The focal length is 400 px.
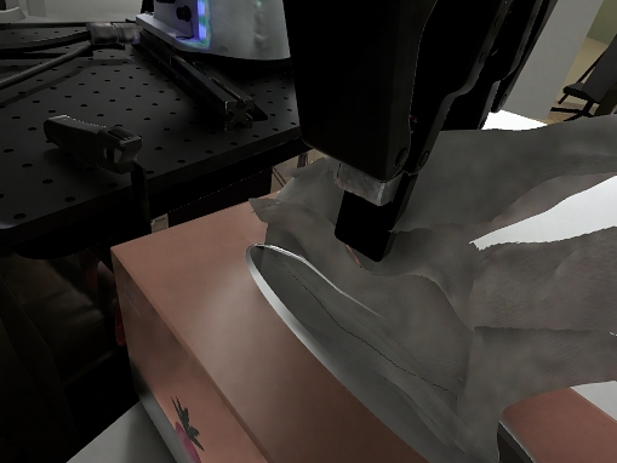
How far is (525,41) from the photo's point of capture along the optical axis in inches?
4.90

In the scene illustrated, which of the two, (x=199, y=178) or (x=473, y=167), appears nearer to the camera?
(x=473, y=167)

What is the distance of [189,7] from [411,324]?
46.0 centimetres

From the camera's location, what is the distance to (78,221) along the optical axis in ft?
0.896

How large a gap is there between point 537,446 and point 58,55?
1.923ft

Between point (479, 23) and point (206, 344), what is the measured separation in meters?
0.142

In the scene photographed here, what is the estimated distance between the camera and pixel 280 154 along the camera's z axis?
42.1 centimetres

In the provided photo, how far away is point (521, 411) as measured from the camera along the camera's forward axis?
0.153 metres

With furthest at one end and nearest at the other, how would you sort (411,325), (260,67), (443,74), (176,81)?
(260,67) → (176,81) → (411,325) → (443,74)

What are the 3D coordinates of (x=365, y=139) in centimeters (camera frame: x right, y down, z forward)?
(1.3, -2.1, 9.1)

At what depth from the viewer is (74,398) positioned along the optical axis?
0.684 meters

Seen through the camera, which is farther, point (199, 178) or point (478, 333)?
point (199, 178)

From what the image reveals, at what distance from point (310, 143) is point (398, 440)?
0.340 ft

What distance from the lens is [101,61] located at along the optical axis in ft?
1.717

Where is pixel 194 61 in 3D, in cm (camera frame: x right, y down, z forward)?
(-13.4, -20.2, 46.7)

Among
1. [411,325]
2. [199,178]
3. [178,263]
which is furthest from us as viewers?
[199,178]

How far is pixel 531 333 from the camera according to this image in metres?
0.123

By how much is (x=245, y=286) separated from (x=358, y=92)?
12.3cm

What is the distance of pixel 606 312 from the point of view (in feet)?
0.337

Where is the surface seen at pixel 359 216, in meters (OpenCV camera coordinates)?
(0.018, -0.006, 0.141)

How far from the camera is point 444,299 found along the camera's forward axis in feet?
0.452

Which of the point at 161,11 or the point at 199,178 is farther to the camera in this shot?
the point at 161,11

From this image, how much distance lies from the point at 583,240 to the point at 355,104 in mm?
57
